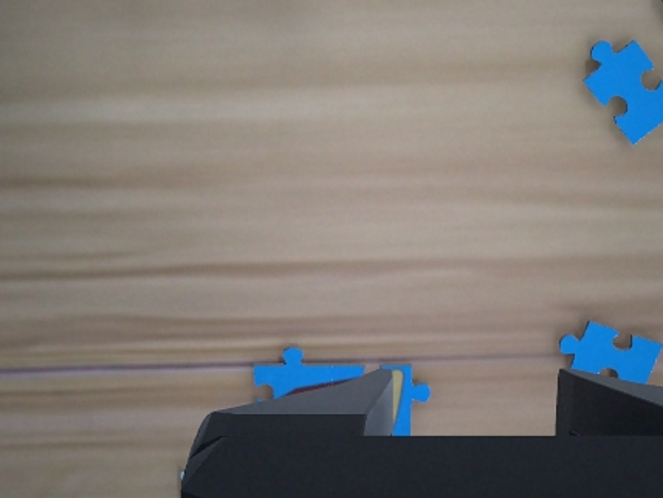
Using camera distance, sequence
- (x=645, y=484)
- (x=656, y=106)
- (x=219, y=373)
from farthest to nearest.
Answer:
(x=219, y=373) > (x=656, y=106) > (x=645, y=484)

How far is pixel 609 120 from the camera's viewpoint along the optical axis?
10.38 inches

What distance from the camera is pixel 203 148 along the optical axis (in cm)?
27.0

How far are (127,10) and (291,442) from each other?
16.4cm

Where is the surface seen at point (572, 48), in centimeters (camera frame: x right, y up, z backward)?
(5.7, 4.7, -25.9)

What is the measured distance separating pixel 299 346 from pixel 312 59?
0.07 metres

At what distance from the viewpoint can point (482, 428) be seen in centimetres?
29.0

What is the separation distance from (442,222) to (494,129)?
0.03m

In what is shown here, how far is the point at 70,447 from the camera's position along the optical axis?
0.30 meters

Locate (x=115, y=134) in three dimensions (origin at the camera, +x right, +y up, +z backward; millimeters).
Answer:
(-52, 28, -270)

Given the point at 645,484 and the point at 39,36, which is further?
the point at 39,36

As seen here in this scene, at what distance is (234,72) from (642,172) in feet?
0.33

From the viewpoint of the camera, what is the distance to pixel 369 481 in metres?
0.12

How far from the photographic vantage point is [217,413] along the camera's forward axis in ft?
0.43

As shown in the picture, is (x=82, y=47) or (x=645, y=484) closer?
(x=645, y=484)

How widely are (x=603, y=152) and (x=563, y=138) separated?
0.01 meters

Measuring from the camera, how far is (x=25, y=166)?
0.27 meters

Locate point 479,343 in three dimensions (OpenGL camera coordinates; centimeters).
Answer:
(3.8, -2.4, -28.3)

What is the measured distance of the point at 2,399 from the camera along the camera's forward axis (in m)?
0.29

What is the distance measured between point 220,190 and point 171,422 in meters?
0.07

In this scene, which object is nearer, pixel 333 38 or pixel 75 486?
pixel 333 38

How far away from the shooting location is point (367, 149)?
268mm

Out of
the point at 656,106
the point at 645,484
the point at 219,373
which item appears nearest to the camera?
the point at 645,484
